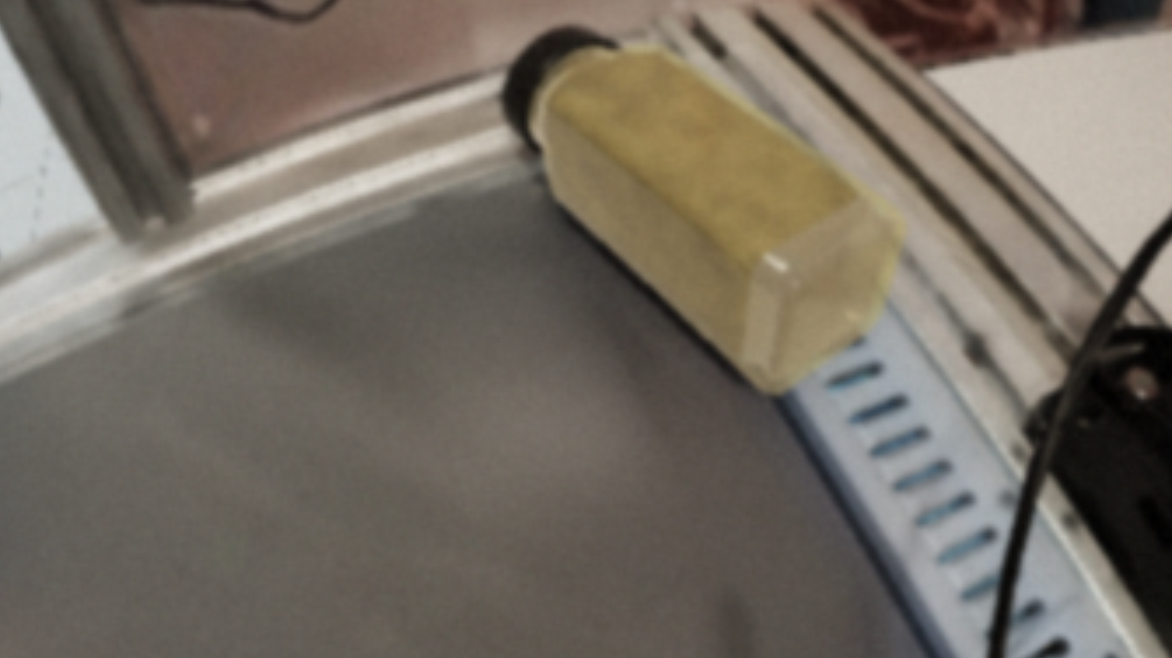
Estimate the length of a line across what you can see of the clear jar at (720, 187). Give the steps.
True size ~ 5.5 cm
Edges: (640, 274), (779, 125)
Size in the image = sqrt((779 - 640)**2 + (274 - 125)**2) = 204 px
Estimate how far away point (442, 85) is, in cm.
30.4
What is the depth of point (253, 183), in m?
0.280
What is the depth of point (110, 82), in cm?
22.0
